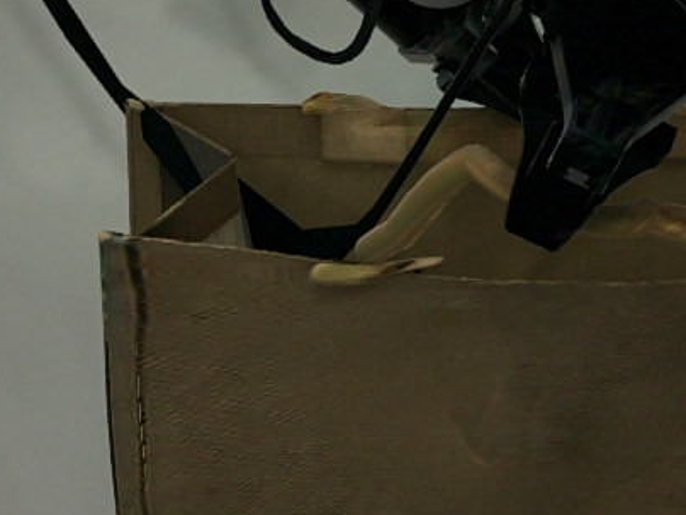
sensor-to-pixel (362, 252) distance (inches):
40.8
pixel (240, 458) camera range (inches):
45.1
pixel (488, 87) camera depth (inches):
45.6
far object pixel (635, 126) vs pixel (591, 388):
pixel (591, 388)
pixel (669, 67) range from camera (inches):
33.0
pixel (189, 271) depth estimate (inches):
42.3
